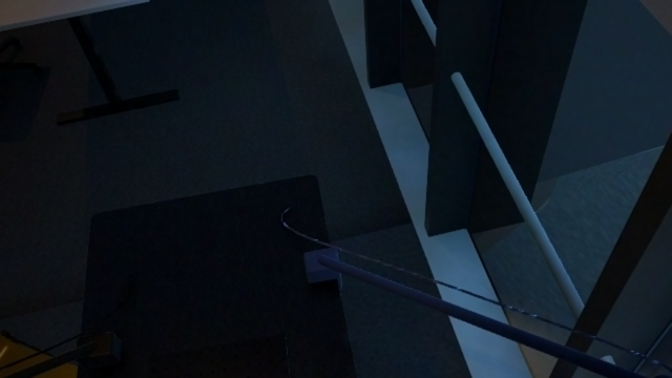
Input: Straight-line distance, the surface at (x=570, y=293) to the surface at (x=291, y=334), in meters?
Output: Around 0.68 metres, point to point.
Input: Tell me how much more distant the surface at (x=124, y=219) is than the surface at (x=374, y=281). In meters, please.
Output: 0.30 metres farther.
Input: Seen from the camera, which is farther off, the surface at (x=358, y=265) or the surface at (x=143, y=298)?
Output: I think the surface at (x=358, y=265).
